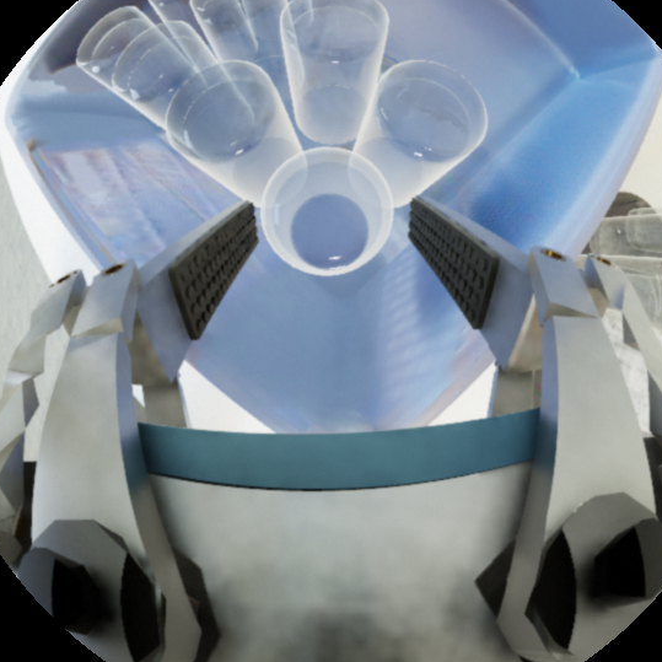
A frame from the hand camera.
Estimate the distance from the camera to pixel (133, 216).
a: 11.6 centimeters
b: 20.5 centimeters
a

I want to know how far pixel (588, 208) is from the camera.
a: 8.9 centimeters
b: 28.8 centimeters
c: 13.2 centimeters
d: 19.4 centimeters
a

camera-to-pixel (572, 97) minus camera-to-pixel (369, 479)?
a: 12.1 centimeters
b: 57.1 centimeters
c: 26.3 centimeters
a

In terms of distance from the camera, does pixel (415, 579) exceed pixel (171, 397)?
a: No
b: Yes
a

Distance of pixel (464, 63) from the lens?
a: 6.3 centimeters
b: 17.1 centimeters
c: 3.8 centimeters
d: 10.3 centimeters
b

What's the length of the vector from pixel (464, 63) to pixel (588, 208)?
a: 22.0 centimeters
b: 15.4 centimeters
a

